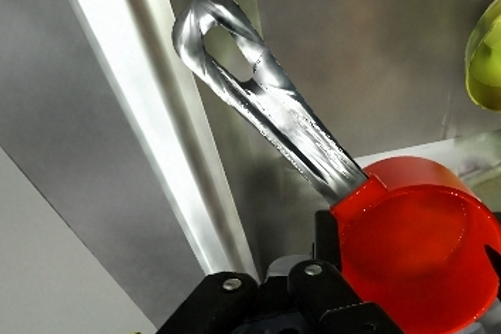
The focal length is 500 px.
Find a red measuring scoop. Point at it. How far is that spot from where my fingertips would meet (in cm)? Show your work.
Where the fingertips would meet: at (407, 233), depth: about 16.8 cm
Red measuring scoop: at (421, 263), depth: about 18.5 cm
Ahead = object depth - fingertip depth = 18.5 - 16.8 = 1.7 cm
Right of the fingertips: about 0.8 cm
Down from the fingertips: about 1.3 cm
Distance = sqrt(ahead^2 + right^2 + down^2) = sqrt(1.7^2 + 0.8^2 + 1.3^2) = 2.3 cm
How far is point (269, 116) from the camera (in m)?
0.14
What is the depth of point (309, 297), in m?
0.11
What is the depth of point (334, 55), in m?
0.39
